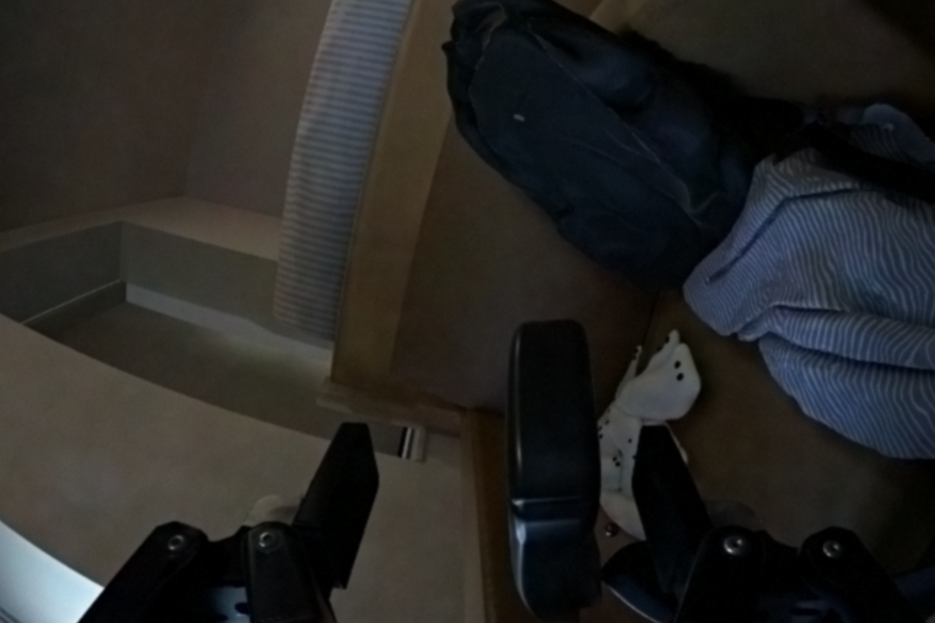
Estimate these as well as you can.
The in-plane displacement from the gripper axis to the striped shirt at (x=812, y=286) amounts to 23.9 centimeters right and 2.5 centimeters down.
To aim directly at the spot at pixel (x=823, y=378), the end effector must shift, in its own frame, down.
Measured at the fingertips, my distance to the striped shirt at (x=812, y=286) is 31.5 centimeters.
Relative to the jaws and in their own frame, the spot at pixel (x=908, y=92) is 33.8 centimeters right, 14.6 centimeters up and 21.4 centimeters forward.
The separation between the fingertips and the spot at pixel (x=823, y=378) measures 31.1 centimeters.
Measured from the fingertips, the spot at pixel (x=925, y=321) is 32.4 centimeters away.
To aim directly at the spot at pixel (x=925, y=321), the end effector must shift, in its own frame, down.
